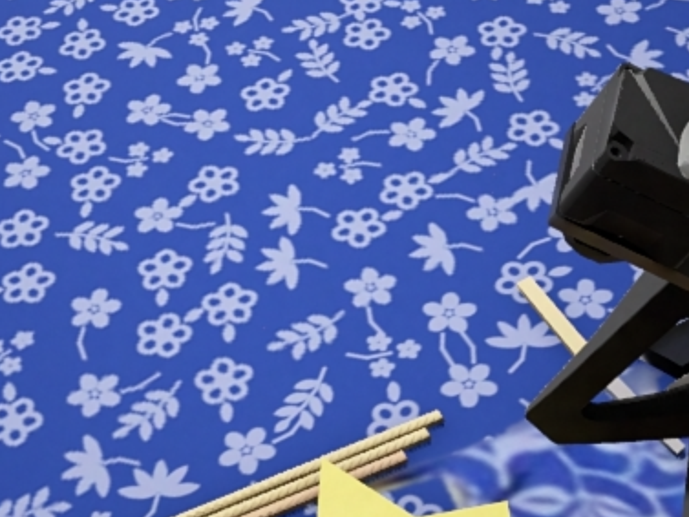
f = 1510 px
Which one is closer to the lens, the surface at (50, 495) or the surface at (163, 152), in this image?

The surface at (50, 495).

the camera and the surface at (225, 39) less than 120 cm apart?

Yep.

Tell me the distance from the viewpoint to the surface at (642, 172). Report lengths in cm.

25.5 cm.

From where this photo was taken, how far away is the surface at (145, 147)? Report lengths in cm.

57.8 cm.

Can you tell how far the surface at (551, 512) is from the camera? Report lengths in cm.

44.9 cm.

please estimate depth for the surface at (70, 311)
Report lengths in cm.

52.5 cm.

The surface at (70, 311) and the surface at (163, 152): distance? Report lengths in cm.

8.2 cm.

